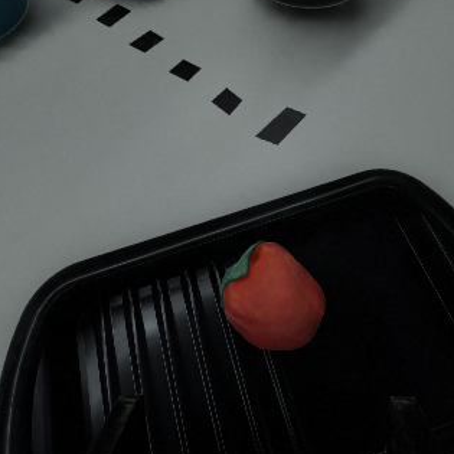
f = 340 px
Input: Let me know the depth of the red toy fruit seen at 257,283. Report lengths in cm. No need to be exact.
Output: 16
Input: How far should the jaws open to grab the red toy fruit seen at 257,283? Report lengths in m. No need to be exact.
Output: 0.05
